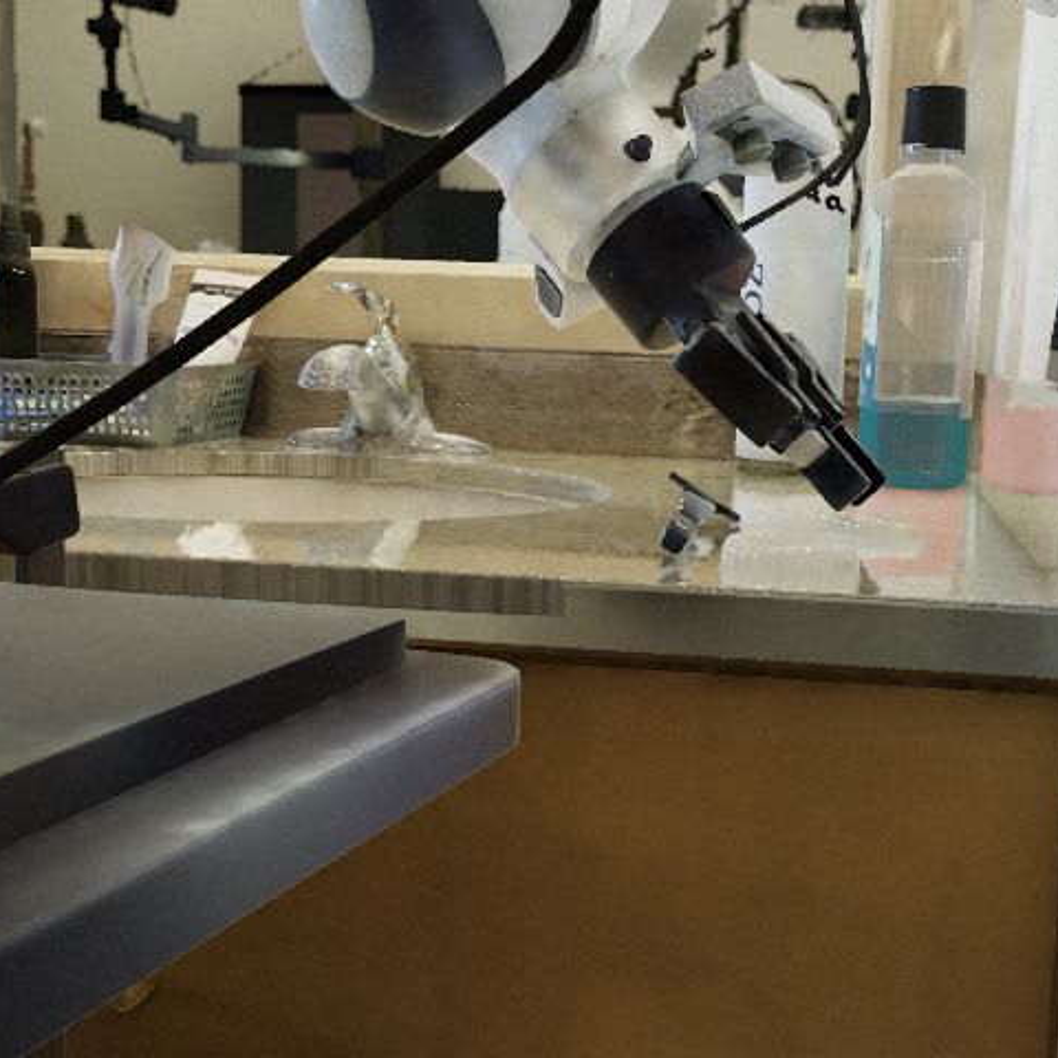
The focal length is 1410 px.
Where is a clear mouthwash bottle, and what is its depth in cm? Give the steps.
Location: (898, 342)
Endpoints: (911, 489), (930, 148)
Span in the image = √((930 − 911)² + (489 − 148)²) = 342 px
Actual span ≈ 22.8 cm
Depth = focal length × actual span ÷ span in the image = 1410 × 22.8 ÷ 342 = 94.0 cm
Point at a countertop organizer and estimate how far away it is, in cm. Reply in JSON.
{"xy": [164, 439], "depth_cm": 99.5}
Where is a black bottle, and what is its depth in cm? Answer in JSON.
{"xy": [12, 311], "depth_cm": 108.2}
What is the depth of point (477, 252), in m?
1.109
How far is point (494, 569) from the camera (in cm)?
56.6
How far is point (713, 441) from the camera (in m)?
1.092
